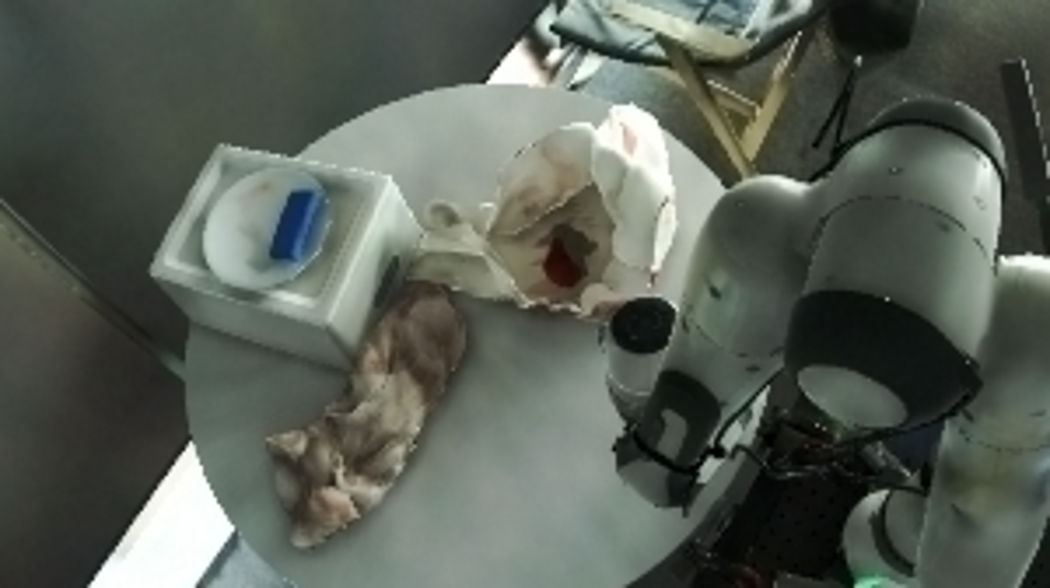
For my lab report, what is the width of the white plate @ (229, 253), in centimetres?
22.1 centimetres
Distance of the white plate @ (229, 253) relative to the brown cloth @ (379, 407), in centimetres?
34.9 centimetres
